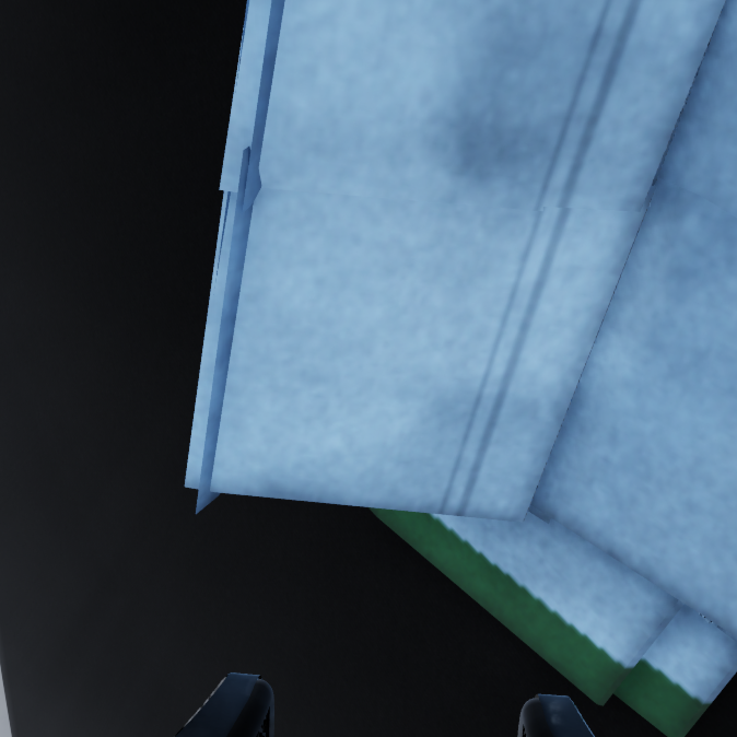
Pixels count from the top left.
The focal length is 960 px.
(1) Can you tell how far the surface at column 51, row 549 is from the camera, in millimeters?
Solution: 436
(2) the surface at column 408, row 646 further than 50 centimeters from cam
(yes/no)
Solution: No
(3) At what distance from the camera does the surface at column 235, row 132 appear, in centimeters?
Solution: 15
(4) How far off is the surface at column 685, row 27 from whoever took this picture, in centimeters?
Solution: 15
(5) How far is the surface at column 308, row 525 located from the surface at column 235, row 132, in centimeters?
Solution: 17
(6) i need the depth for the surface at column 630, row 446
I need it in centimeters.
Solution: 19
